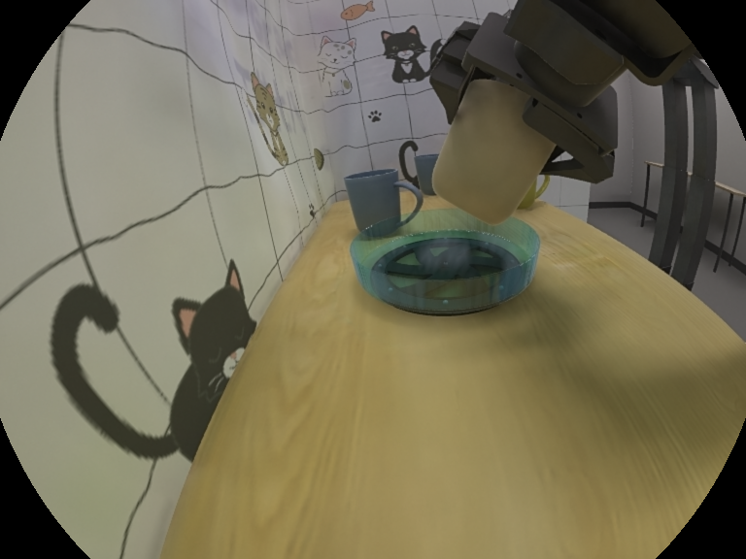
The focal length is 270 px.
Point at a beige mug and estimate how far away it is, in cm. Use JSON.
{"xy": [497, 155], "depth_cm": 16.2}
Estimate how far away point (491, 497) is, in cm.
9.7
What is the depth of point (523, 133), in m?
0.150
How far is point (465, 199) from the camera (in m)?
0.184
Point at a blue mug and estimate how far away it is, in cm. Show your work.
Pixel: (366, 200)
Edge pixels: (350, 204), (415, 186)
Apparent size = sqrt((415 - 350)^2 + (204 - 186)^2) = 67 px
True size ≈ 10.4 cm
Depth = focal length * true size / apparent size = 270 * 10.4 / 67 = 41.9 cm
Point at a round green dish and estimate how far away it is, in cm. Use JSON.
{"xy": [416, 252], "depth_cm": 32.7}
